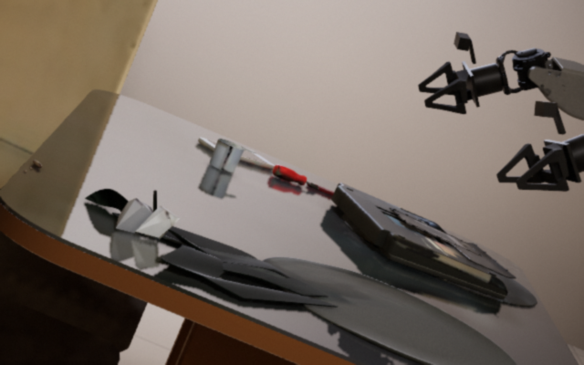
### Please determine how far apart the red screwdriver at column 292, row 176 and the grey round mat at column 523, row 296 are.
approximately 48 centimetres

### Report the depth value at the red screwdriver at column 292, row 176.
approximately 297 centimetres

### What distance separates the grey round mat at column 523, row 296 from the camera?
approximately 282 centimetres

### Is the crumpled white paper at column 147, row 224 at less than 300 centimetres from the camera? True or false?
true

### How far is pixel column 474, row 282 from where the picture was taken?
approximately 267 centimetres

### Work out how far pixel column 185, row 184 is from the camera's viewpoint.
approximately 255 centimetres

